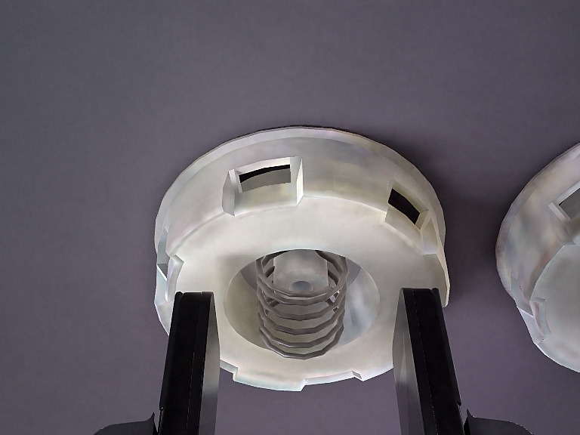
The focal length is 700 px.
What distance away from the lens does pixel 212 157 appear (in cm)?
14.2

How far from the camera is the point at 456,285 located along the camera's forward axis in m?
0.170

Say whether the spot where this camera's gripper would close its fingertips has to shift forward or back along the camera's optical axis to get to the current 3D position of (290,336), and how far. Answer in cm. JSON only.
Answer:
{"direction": "forward", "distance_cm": 2.2}

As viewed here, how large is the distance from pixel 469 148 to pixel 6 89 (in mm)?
92

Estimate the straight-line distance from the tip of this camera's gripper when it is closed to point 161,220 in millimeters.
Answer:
40

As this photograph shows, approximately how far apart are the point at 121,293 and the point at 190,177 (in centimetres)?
4.2

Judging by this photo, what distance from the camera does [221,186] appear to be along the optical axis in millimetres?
134

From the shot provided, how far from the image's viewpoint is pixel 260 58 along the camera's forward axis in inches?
5.09

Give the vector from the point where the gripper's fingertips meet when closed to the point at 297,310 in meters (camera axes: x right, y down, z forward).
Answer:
(-0.001, 0.002, 0.027)

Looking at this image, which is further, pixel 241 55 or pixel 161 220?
pixel 161 220

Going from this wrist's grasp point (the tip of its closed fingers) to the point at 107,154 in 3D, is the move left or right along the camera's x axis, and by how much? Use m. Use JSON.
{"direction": "left", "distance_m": 0.040}

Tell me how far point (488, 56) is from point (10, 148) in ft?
0.314

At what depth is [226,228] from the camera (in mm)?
133

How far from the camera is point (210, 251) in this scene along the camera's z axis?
0.449ft

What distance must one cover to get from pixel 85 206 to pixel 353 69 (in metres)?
0.065

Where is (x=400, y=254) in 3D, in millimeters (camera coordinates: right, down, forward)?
(22, 7, 138)

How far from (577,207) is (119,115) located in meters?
0.096

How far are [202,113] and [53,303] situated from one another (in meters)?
0.069

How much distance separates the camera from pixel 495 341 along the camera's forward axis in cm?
18.4

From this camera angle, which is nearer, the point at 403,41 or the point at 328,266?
the point at 403,41

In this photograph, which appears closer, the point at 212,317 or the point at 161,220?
the point at 212,317

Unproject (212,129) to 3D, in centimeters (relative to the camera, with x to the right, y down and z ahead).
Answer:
(-1.5, -1.8, 13.9)

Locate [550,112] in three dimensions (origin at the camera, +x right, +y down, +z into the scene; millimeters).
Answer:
(51, -21, 138)

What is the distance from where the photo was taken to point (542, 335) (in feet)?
0.508

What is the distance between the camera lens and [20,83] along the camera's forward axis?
0.434 feet
